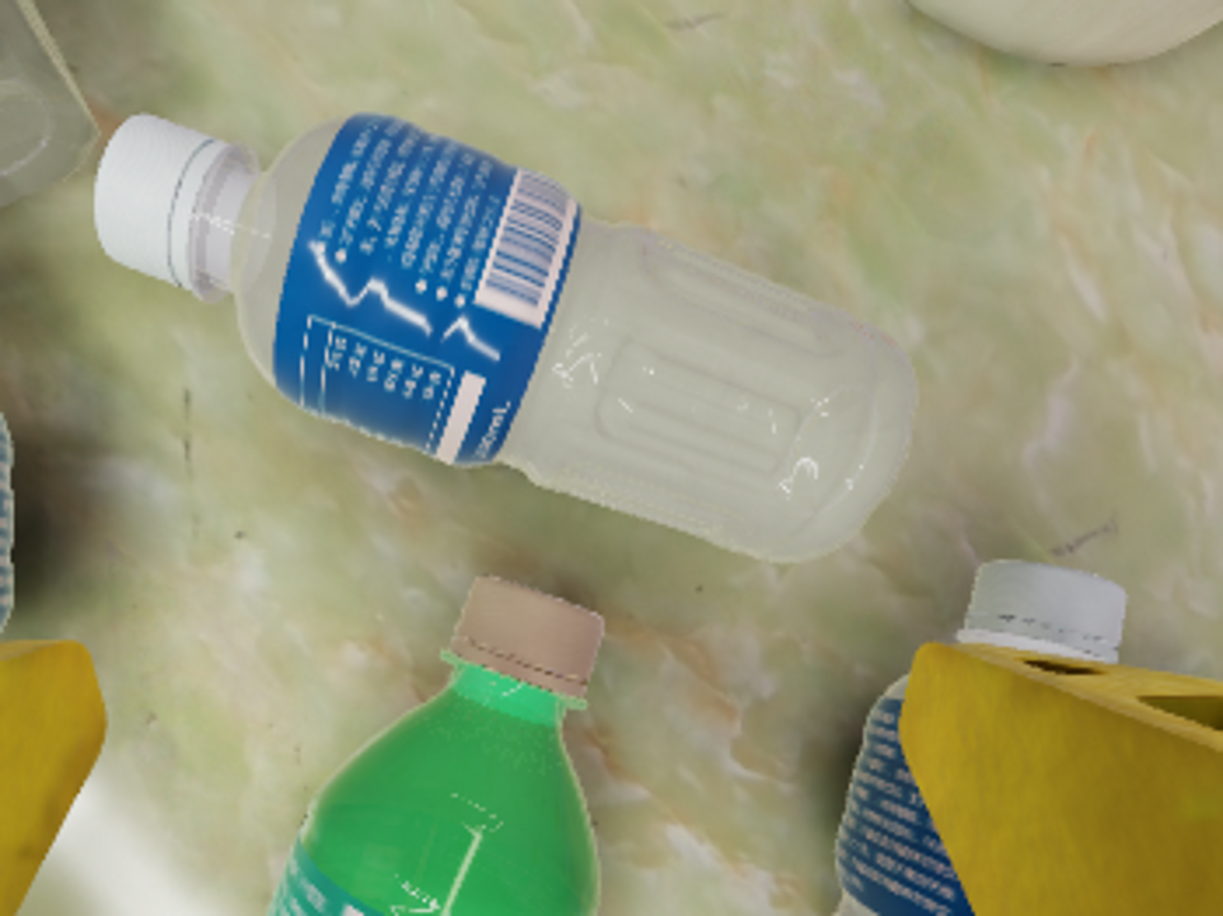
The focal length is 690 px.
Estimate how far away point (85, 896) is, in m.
0.156
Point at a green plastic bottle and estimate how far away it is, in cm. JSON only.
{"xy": [504, 865], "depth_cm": 11.7}
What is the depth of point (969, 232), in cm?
22.2
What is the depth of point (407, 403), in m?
0.133
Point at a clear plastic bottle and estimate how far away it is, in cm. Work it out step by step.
Pixel: (462, 354)
Opposite edges: (196, 204), (897, 474)
Apparent size = sqrt((897 - 196)**2 + (474 - 204)**2) = 751 px
Real size ~ 14.7 cm
Depth = focal length * real size / apparent size = 690 * 14.7 / 751 = 13.5 cm
